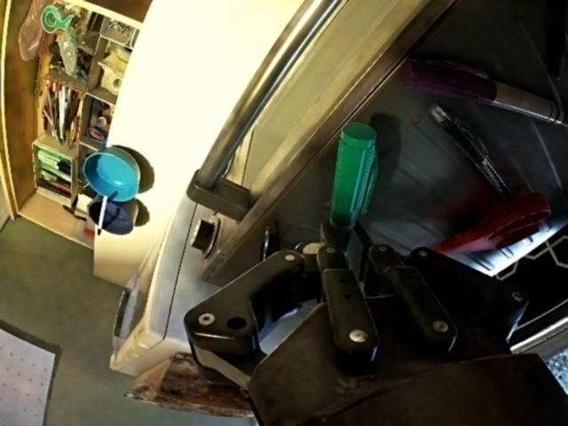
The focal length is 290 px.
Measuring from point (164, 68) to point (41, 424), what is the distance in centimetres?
94.1

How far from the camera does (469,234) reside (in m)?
0.20

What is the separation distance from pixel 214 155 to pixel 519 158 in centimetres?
22.2

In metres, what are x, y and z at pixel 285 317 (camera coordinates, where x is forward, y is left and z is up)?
(0.118, -0.001, -0.045)

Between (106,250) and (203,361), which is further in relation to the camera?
(106,250)

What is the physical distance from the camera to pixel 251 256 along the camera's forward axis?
0.814ft

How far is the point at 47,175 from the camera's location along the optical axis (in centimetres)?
68.3

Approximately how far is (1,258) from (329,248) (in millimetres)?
1081

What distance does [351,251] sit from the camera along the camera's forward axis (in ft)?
0.51

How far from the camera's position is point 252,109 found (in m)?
0.16

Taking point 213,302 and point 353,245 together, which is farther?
point 353,245

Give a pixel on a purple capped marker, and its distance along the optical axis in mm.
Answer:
(419,73), 113 mm

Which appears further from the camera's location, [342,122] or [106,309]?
[106,309]

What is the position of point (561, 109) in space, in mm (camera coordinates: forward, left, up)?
(114, -180, 67)

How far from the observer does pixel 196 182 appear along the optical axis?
0.20 metres

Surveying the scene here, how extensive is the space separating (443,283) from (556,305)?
1.274ft

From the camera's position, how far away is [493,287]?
0.09m

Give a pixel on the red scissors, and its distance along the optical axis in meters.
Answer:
(496, 232), 0.193 meters

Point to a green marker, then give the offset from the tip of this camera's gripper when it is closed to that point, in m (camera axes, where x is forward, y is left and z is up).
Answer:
(358, 165), offset (-0.053, 0.001, 0.033)

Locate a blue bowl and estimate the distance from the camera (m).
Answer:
(117, 164), 0.475 m

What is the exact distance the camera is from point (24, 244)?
2.271 ft
